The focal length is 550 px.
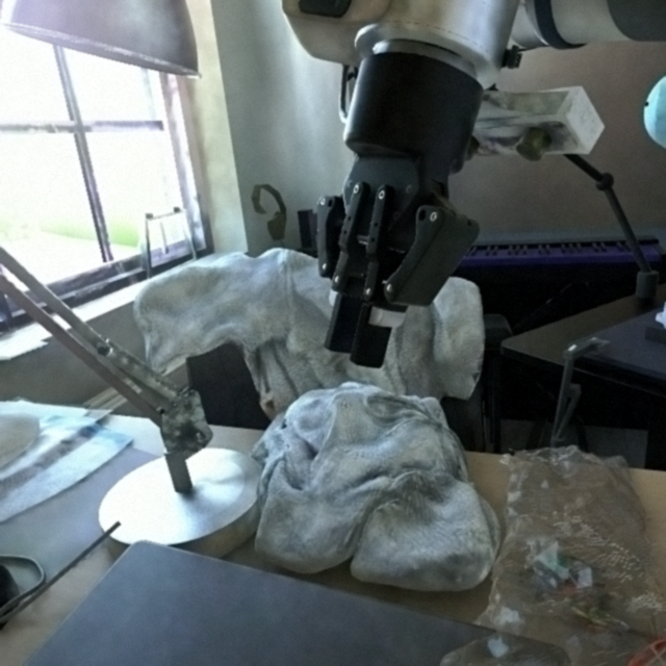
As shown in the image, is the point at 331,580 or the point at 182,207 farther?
the point at 182,207

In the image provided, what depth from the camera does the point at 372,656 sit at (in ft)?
1.185

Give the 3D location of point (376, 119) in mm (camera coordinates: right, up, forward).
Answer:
(24, 117, 303)

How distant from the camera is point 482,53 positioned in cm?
29.4

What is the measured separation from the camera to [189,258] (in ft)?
6.295

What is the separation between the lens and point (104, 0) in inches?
14.97

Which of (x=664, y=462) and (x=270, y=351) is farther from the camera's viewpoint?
(x=664, y=462)

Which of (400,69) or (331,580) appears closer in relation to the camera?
(400,69)

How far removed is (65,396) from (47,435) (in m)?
0.535

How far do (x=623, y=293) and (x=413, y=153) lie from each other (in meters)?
1.886

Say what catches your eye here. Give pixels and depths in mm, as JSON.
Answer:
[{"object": "silver desk lamp", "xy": [174, 493], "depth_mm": 573}, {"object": "plastic sleeve", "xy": [80, 445], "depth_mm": 760}, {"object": "grey cloth", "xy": [325, 474], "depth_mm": 510}]

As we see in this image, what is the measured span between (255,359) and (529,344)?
52.4cm

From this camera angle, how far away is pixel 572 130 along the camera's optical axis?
0.324 m

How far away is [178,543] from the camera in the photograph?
1.651ft

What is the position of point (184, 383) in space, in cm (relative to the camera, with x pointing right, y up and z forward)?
(-40.4, -13.8, 150.6)

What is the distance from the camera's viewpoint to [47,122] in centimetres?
144.1

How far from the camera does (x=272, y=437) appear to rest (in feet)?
2.018

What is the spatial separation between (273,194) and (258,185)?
0.134m
